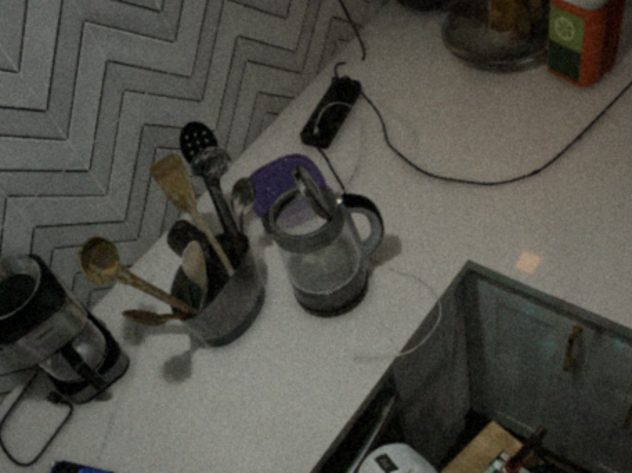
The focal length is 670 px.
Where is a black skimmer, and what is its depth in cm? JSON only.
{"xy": [221, 205], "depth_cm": 126.0}
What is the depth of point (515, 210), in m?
1.364
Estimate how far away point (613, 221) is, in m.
1.303
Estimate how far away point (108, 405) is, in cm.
131.1
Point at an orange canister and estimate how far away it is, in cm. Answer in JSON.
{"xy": [596, 29], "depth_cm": 137.4}
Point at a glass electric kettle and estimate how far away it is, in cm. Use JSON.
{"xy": [317, 264], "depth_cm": 118.4}
